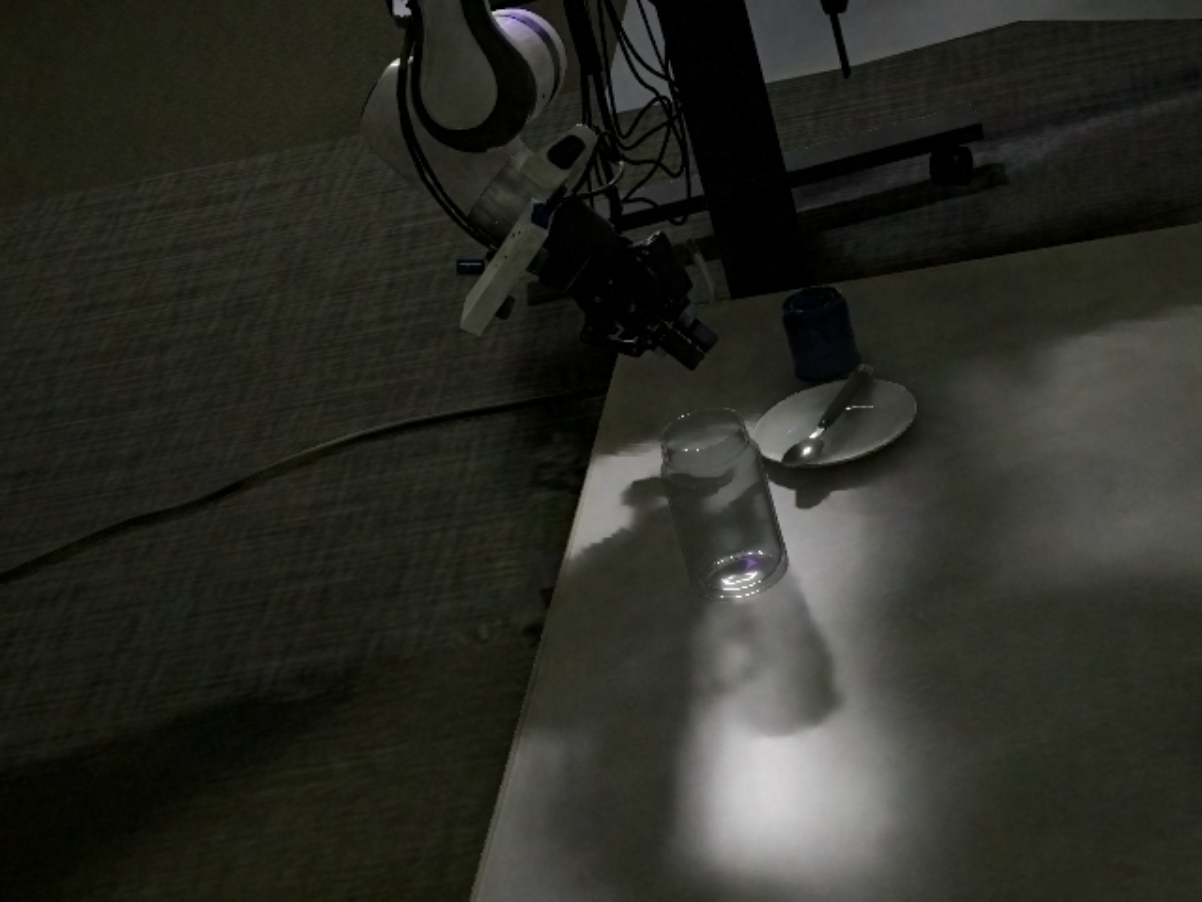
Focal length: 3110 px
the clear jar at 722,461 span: 0.5 feet
